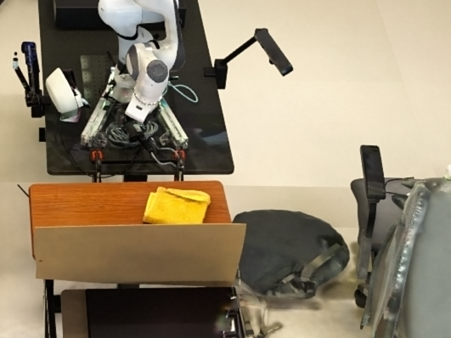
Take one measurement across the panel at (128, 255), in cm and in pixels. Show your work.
Actual size ≈ 59.6 cm
Edges: (34, 255), (241, 255)
Size in the image = 241 - 34 = 207 px
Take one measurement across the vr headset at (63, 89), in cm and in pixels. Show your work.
Actual size ≈ 17.8 cm
Edges: (54, 71), (78, 119)
Size in the image = √((78 - 54)² + (119 - 71)²) = 54 px
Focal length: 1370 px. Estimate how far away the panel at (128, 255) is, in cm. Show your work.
Distance = focal length × actual size / size in the image = 1370 × 59.6 / 207 = 394.5 cm
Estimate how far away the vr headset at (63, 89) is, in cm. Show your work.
Distance = focal length × actual size / size in the image = 1370 × 17.8 / 54 = 451.6 cm
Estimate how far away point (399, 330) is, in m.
4.22
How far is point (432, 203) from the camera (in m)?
3.92
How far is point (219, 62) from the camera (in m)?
4.77
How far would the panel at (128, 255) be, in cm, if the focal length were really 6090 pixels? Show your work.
Distance = focal length × actual size / size in the image = 6090 × 59.6 / 207 = 1753.4 cm
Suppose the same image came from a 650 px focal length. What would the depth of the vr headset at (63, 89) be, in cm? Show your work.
Distance = focal length × actual size / size in the image = 650 × 17.8 / 54 = 214.3 cm
